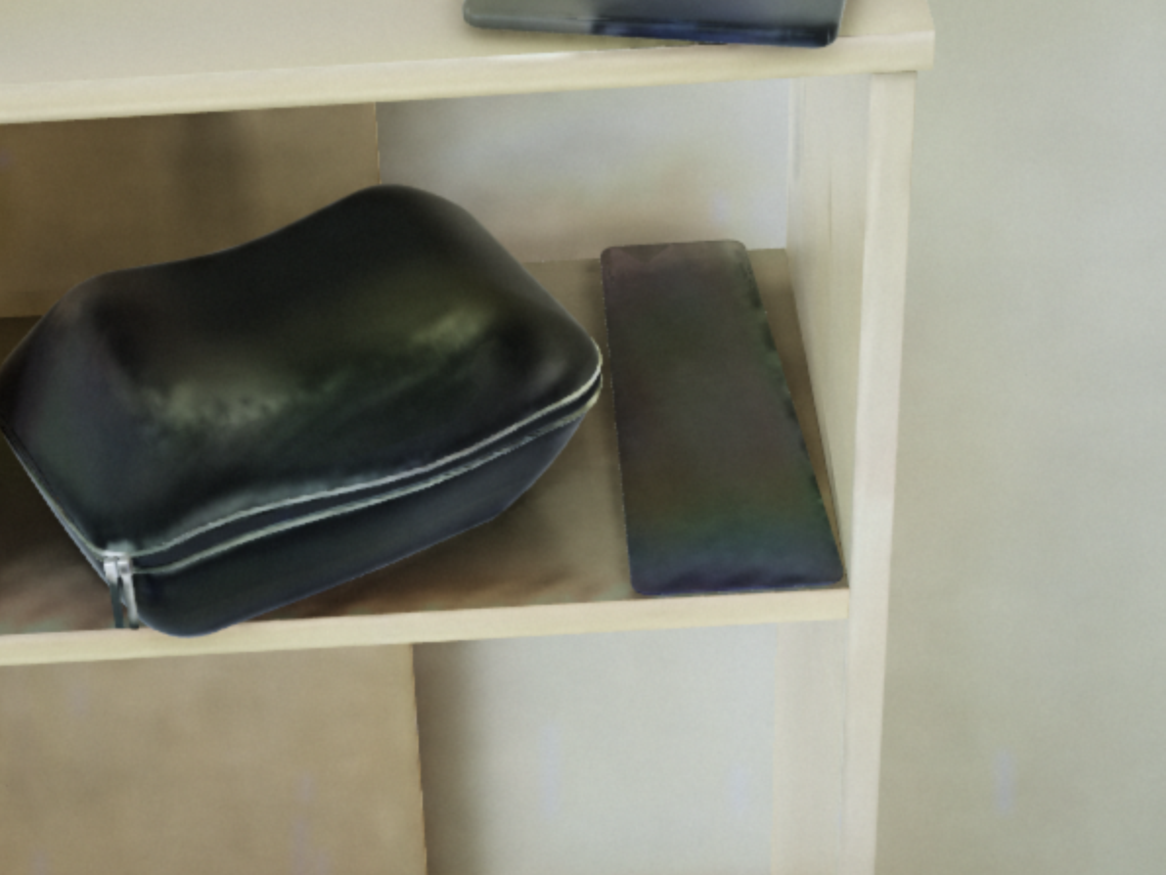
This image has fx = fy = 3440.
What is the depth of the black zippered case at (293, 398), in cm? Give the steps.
Actual size ~ 23.1 cm
Endpoints: (45, 498), (552, 295)
Apparent size = sqrt((552 - 45)**2 + (498 - 295)**2) = 546 px
Depth = focal length * actual size / apparent size = 3440 * 23.1 / 546 = 145.5 cm
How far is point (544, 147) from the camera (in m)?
1.660
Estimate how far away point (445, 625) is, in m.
1.471
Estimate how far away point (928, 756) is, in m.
1.935
